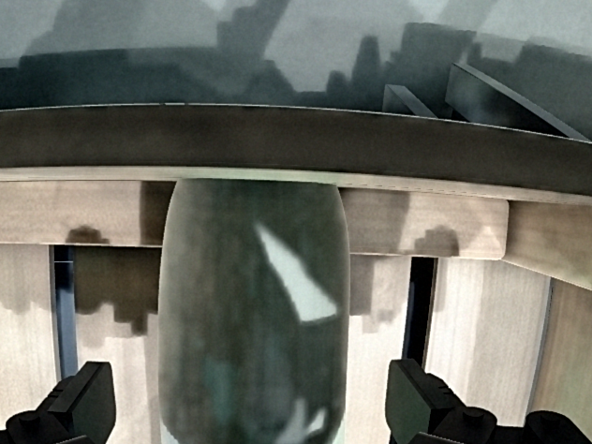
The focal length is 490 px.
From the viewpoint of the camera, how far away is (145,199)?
16.8 centimetres

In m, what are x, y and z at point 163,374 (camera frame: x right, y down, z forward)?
(-0.036, 0.041, 0.126)

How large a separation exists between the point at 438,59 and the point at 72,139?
564 millimetres

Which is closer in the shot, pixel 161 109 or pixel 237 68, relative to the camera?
pixel 161 109

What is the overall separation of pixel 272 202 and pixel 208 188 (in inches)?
0.63

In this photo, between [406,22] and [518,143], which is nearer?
[518,143]

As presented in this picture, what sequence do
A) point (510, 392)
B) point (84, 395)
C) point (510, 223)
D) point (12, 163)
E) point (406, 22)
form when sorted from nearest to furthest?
point (12, 163) < point (84, 395) < point (510, 223) < point (510, 392) < point (406, 22)

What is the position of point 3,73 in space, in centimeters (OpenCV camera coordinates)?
(-34.8, -18.9, 50.6)

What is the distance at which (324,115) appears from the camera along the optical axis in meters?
0.050

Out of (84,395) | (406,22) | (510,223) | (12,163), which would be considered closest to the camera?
(12,163)

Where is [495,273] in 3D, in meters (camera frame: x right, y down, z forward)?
(0.086, 0.020, 0.198)

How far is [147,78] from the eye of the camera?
1.747ft

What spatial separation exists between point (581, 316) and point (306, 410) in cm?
12.8

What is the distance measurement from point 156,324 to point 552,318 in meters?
0.171

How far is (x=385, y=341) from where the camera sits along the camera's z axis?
0.197 meters

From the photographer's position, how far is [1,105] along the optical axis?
52.5cm

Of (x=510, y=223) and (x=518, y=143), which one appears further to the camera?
(x=510, y=223)

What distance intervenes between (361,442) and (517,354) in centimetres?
8.1

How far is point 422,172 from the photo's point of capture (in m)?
0.051

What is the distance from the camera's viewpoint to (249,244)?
0.112 meters

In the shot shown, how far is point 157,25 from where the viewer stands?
0.503 m

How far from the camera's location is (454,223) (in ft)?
0.585
